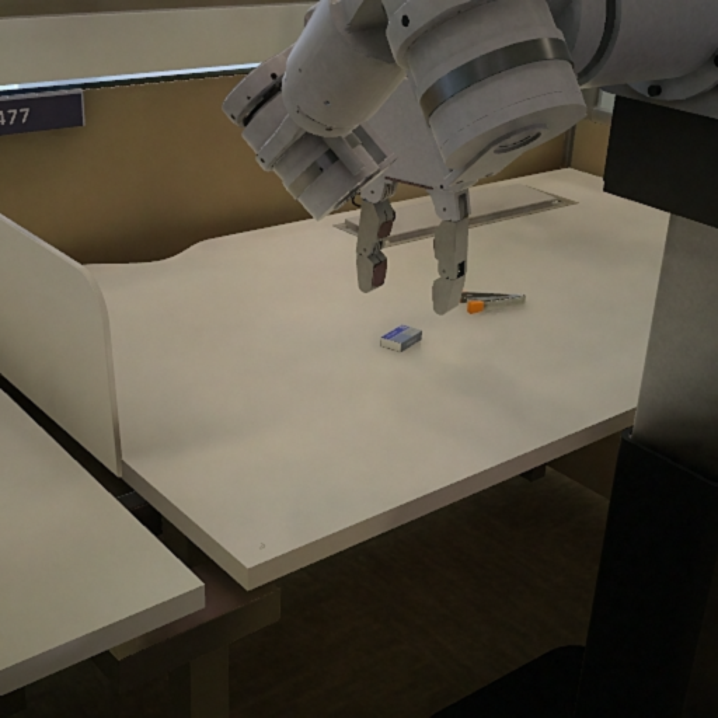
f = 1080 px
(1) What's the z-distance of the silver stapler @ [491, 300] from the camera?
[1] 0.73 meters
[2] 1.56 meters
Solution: 2
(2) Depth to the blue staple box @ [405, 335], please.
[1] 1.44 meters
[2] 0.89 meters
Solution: 1
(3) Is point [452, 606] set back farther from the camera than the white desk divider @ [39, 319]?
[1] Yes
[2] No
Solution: 1
